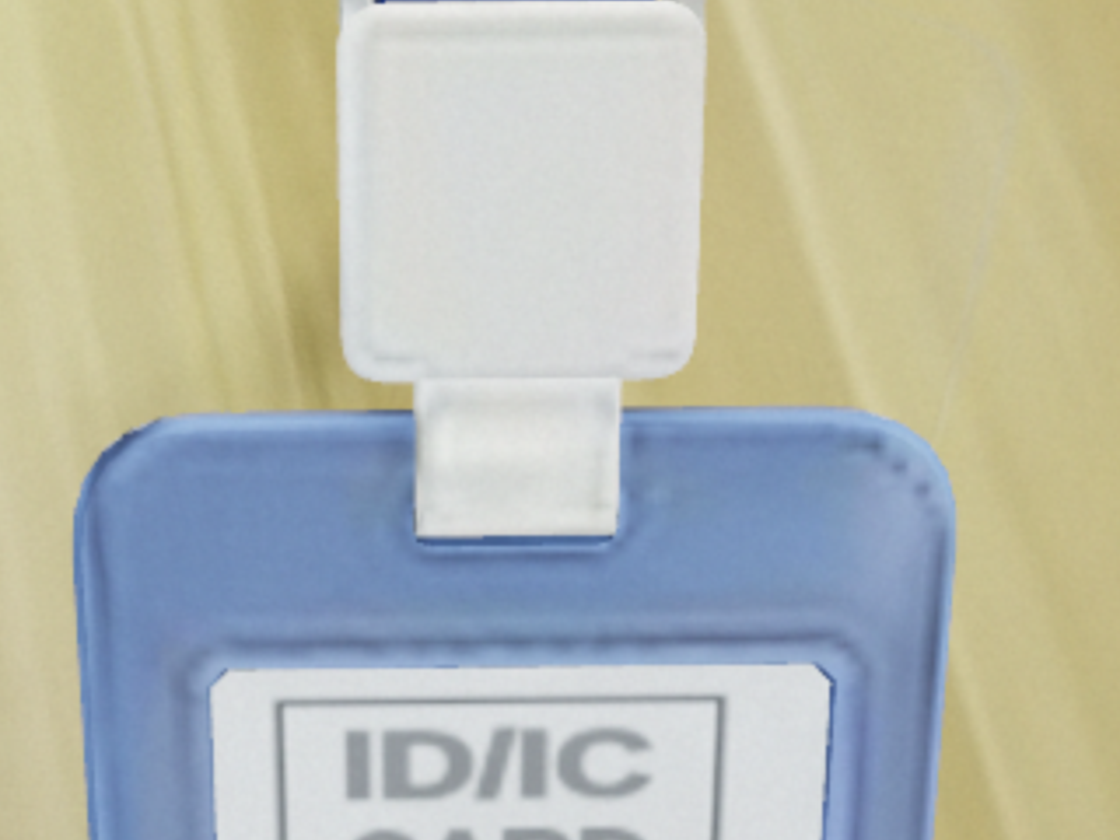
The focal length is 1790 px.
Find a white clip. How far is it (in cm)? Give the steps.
Pixel: (474, 169)
Edges: (521, 0), (521, 535)
Span in the image = 535 − 0 = 535 px
Actual span ≈ 3.8 cm
Distance from the camera = focal length × actual span ÷ span in the image = 1790 × 3.8 ÷ 535 = 12.7 cm
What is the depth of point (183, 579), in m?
0.14
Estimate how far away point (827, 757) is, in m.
0.14
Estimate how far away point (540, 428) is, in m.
0.13
